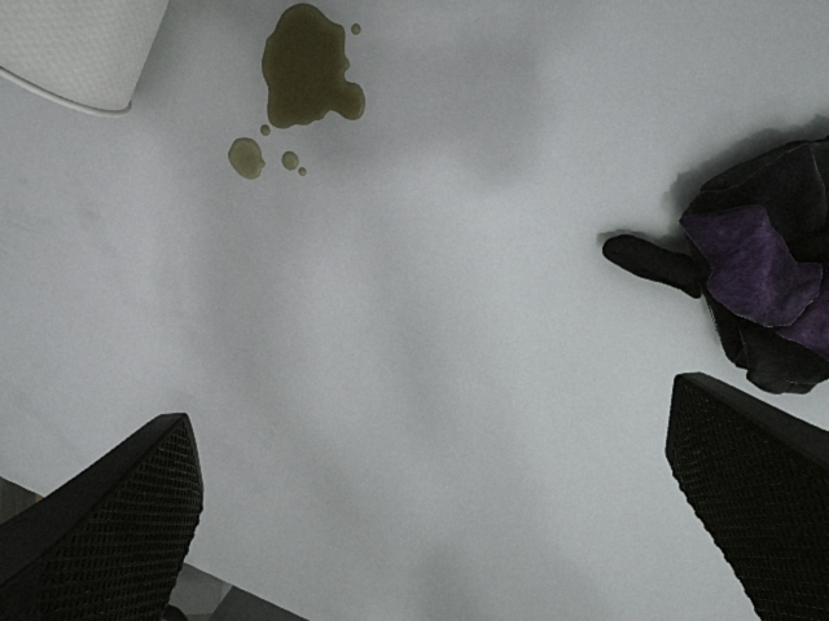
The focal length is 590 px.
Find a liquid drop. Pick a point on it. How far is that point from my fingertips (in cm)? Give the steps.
Where the fingertips would meet: at (432, 421), depth ≈ 12.7 cm
Liquid drop: at (250, 164), depth ≈ 29.1 cm
Ahead = object depth − fingertip depth = 29.1 − 12.7 = 16.4 cm
Right of the fingertips ≈ -8.5 cm
Down from the fingertips ≈ -9.6 cm
Straight-line distance = √(ahead² + right² + down²) = √(16.4² + (-8.5)² + (-9.6)²) = 20.8 cm
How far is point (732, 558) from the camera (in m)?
0.107
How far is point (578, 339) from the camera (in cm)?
27.6
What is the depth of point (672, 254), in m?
0.242
